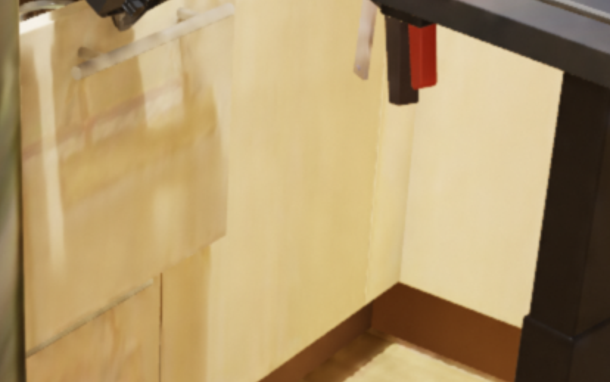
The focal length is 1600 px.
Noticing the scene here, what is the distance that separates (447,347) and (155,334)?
0.631 meters

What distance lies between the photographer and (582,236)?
4.026 feet

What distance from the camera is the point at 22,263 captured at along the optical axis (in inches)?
49.80

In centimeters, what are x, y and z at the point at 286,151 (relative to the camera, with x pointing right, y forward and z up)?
(-2.0, 177.9, 4.4)

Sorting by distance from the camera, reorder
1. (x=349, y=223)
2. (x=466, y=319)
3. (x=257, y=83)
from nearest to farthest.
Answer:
(x=257, y=83), (x=349, y=223), (x=466, y=319)

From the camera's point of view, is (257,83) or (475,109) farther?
(475,109)

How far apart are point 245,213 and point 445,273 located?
0.415 meters

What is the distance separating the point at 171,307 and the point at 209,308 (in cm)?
7.4

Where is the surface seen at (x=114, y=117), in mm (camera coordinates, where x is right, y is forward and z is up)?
(-163, 1362, 63)

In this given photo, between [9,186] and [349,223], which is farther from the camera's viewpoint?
[349,223]

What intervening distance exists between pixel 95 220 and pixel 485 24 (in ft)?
1.901

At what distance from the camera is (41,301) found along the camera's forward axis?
53.32 inches

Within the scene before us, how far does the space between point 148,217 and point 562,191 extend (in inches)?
15.87

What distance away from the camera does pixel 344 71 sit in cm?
183.2

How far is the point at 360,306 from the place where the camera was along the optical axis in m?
2.043

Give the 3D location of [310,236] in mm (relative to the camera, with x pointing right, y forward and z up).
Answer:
(6, 1881, -54)

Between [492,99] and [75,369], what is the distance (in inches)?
25.61

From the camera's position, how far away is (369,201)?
1978 mm

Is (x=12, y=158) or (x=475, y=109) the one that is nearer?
(x=12, y=158)

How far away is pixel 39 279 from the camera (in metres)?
1.342

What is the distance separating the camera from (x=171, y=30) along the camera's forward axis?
1.342 m

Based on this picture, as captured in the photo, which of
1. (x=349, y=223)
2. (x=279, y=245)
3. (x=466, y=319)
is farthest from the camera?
(x=466, y=319)

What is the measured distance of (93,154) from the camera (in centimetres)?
135.3
